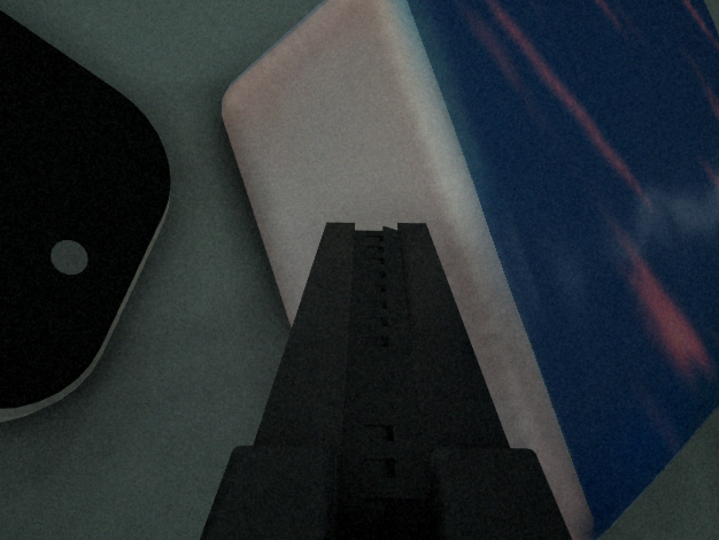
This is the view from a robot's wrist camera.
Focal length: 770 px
Q1. Give me the range from the camera to the point at column 264, row 132. Use millimeters. Format: JSON
A1. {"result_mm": 148}

Q2. Tell me the distance from the viewpoint to the point at column 505, row 416. Use millimeters. Format: JSON
A2. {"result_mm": 119}

Q3. Work out how far the point at column 592, row 191 is from the camera's viewpoint. Use millimeters. Format: JSON
A3. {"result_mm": 140}

Q4. Tell me how far into the scene the point at column 207, row 64 sits, measured from the camera. Use millimeters. Format: JSON
A4. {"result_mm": 164}

Q5. Could you tell me how far apart the point at column 592, row 191 and the point at column 264, row 132 really are in millimeters? Format: JSON
A5. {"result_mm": 62}

Q6. is the point at column 372, row 124 further away than 90 mm from cam
Format: JSON
A6. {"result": true}

